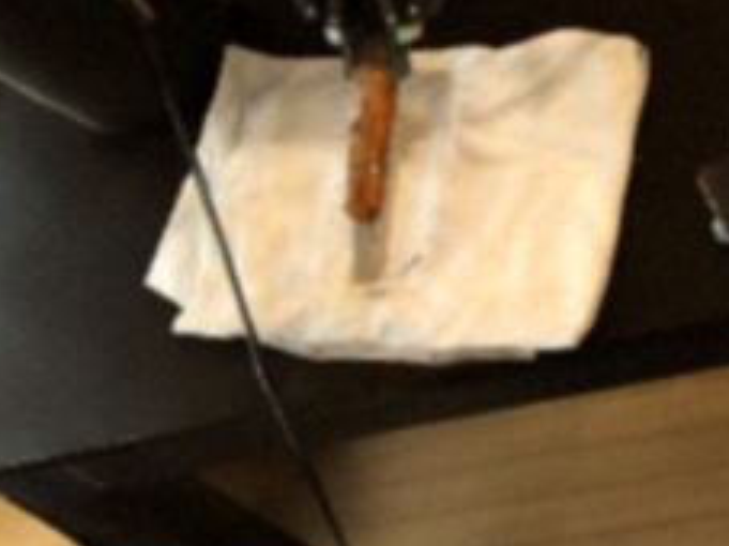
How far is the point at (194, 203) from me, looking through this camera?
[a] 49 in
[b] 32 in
a
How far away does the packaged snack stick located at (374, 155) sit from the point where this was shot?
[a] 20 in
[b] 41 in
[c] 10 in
b
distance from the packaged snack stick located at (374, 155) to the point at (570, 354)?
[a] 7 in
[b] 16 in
a
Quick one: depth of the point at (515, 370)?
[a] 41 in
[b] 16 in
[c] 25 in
a
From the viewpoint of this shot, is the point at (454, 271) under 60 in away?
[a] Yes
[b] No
a
